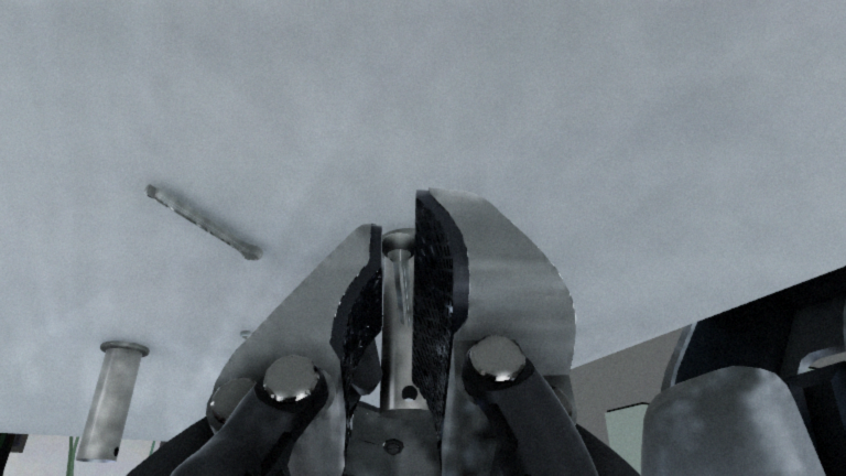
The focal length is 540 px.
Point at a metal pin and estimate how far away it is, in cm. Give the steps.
Location: (110, 431)
Edge pixels: (100, 462), (126, 341)
Apparent size = sqrt((126 - 100)^2 + (462 - 341)^2) = 124 px
Real size: about 6.6 cm
Distance = focal length * real size / apparent size = 540 * 6.6 / 124 = 28.7 cm
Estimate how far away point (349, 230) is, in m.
0.203
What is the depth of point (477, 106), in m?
0.143
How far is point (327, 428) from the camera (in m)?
0.086
